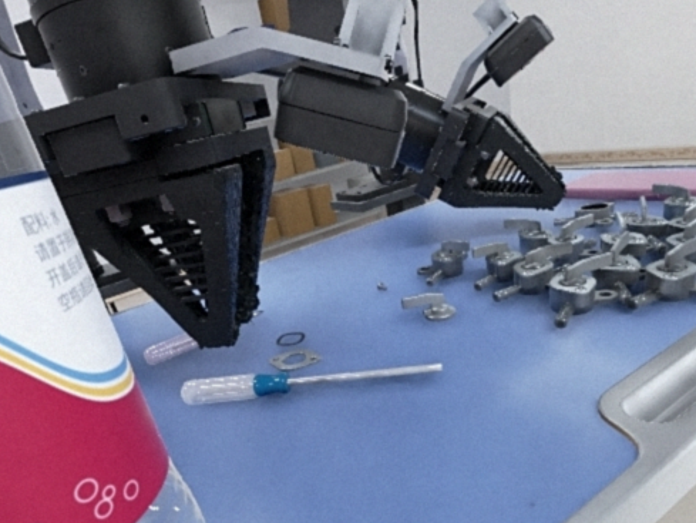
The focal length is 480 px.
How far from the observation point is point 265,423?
0.202m

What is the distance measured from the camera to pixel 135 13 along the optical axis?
16.6 centimetres

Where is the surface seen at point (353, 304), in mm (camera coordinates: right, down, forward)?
(4, 34, 320)

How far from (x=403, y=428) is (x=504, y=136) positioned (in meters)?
0.251

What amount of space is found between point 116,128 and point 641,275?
258 mm

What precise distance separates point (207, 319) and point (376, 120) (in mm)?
106

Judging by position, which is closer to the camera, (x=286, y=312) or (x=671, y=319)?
(x=671, y=319)

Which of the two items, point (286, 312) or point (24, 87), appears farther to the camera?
point (24, 87)

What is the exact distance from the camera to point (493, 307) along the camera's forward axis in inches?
10.79

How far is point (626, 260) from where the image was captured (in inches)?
10.38

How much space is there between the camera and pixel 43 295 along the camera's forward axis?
0.095 metres

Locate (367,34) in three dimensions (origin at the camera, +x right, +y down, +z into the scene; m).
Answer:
(0.007, -0.078, 0.190)

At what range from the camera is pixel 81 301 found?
0.347 feet

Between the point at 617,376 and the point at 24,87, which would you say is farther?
the point at 24,87

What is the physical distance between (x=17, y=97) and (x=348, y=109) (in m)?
0.382

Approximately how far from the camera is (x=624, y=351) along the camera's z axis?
0.676 feet

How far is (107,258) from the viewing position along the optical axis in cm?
18.6
